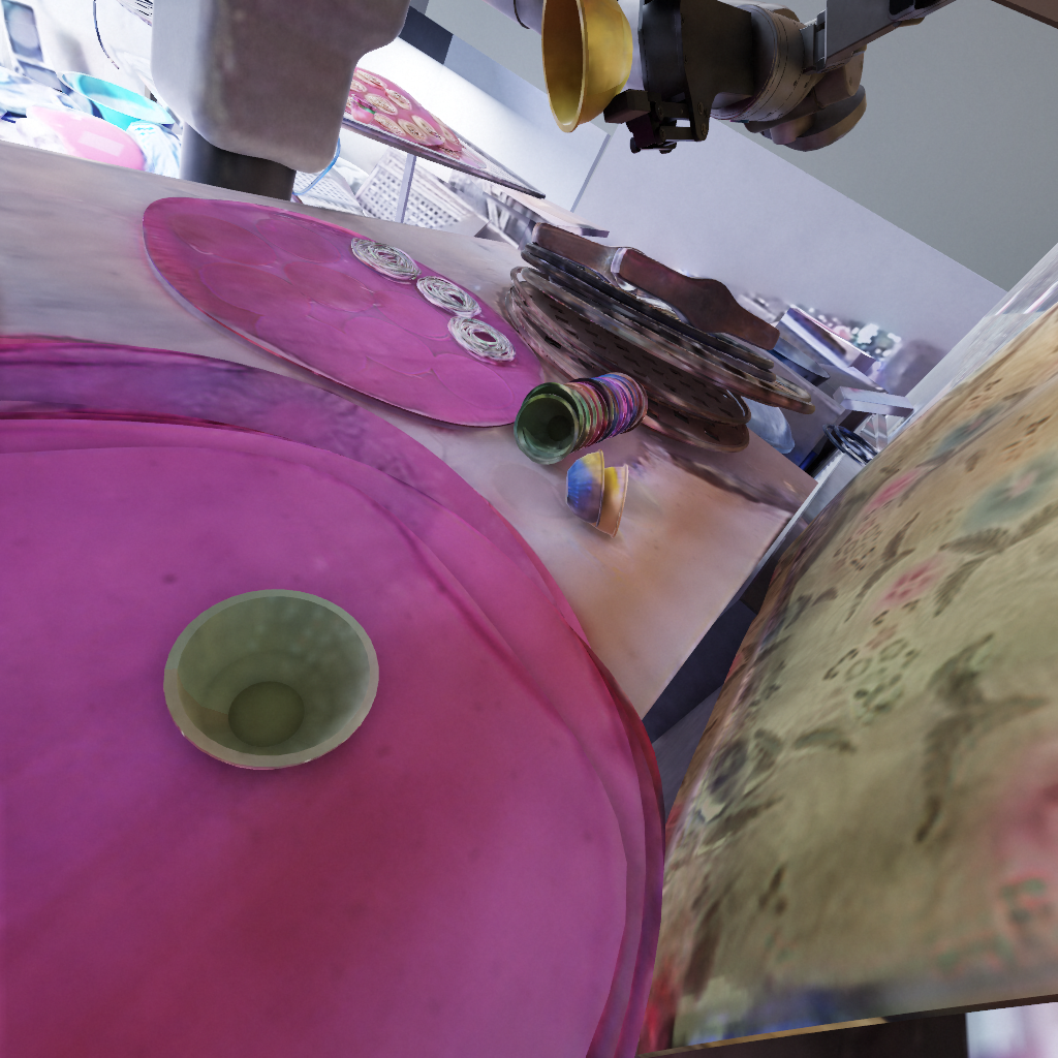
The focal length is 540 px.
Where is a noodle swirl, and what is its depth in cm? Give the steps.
Location: (439, 294)
Edge pixels: (417, 280), (480, 312)
Apparent size = sqrt((480 - 417)^2 + (312 - 280)^2) = 71 px
Real size ≈ 7.6 cm
Depth = focal length * real size / apparent size = 540 * 7.6 / 71 = 57.8 cm
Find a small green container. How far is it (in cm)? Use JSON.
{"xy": [253, 654], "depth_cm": 19.0}
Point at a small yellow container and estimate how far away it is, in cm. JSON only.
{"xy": [591, 49], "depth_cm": 24.2}
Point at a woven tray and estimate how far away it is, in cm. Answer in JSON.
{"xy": [666, 344], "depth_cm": 55.6}
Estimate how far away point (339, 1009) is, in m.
0.14
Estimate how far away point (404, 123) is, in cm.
142.8
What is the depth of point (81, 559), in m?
0.20
